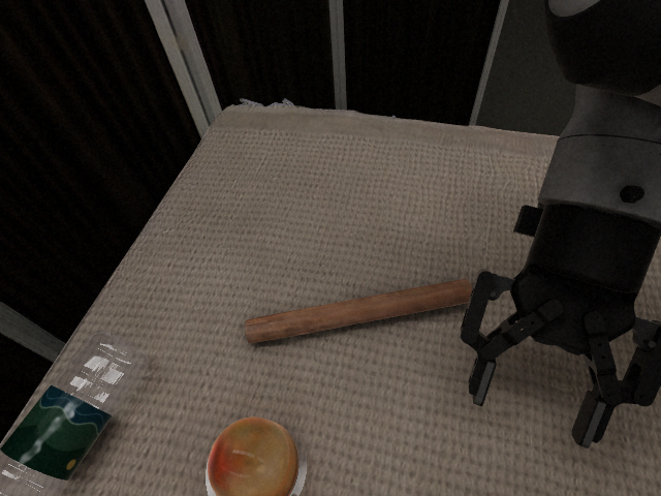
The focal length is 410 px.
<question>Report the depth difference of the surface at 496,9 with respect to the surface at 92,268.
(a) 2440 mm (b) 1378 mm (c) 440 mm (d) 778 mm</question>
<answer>c</answer>
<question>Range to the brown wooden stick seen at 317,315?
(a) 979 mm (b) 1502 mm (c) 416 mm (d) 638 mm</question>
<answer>c</answer>
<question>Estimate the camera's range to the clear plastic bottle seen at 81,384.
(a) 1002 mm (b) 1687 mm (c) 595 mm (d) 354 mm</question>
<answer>d</answer>
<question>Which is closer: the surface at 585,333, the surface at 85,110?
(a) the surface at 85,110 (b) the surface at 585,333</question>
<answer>b</answer>
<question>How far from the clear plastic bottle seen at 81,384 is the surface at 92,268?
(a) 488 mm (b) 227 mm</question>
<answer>a</answer>
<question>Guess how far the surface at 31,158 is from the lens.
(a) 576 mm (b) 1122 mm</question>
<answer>a</answer>
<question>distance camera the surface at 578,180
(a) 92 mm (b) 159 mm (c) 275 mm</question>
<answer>c</answer>
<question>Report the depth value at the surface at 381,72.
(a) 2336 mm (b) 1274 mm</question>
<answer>b</answer>
